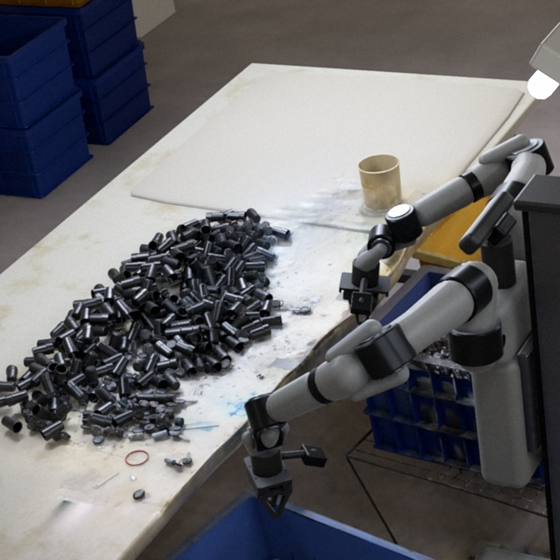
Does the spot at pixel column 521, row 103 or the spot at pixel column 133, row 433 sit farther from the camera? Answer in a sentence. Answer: Measured from the camera, the farther of the spot at pixel column 521, row 103 and the spot at pixel column 133, row 433 is the spot at pixel column 521, row 103.
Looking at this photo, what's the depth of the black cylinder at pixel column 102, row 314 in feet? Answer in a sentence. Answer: Looking through the camera, the black cylinder at pixel column 102, row 314 is about 11.6 ft away.
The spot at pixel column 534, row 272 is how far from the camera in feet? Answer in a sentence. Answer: Along the camera's viewing axis, the spot at pixel column 534, row 272 is 9.6 ft out.
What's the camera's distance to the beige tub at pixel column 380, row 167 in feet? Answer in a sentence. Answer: The picture puts the beige tub at pixel column 380, row 167 at a depth of 13.1 ft.
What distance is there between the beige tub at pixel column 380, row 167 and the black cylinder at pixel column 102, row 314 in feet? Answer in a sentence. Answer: Taking depth into account, the beige tub at pixel column 380, row 167 and the black cylinder at pixel column 102, row 314 are 2.7 ft apart.
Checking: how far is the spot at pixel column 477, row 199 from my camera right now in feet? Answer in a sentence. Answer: From the viewpoint of this photo, the spot at pixel column 477, row 199 is 11.0 ft away.
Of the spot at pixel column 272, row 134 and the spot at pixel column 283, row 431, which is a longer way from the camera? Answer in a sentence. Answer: When the spot at pixel column 272, row 134 and the spot at pixel column 283, row 431 are compared by camera distance, the farther is the spot at pixel column 272, row 134.
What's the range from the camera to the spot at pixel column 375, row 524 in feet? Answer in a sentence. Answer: The depth of the spot at pixel column 375, row 524 is 13.6 ft.
